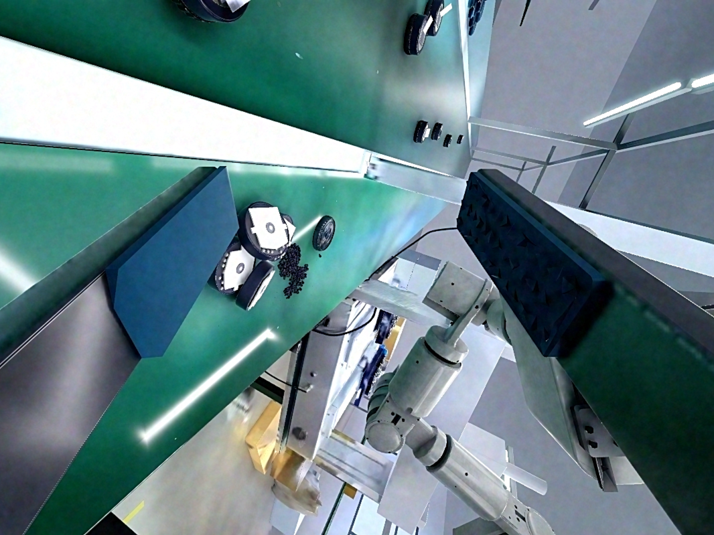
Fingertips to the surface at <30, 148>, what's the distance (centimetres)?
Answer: 14.7 cm
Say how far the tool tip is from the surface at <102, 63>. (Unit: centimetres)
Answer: 15.4 cm
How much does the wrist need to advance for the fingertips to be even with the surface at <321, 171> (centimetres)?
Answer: 30.2 cm
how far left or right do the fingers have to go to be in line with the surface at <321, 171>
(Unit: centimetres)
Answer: 2.7 cm left
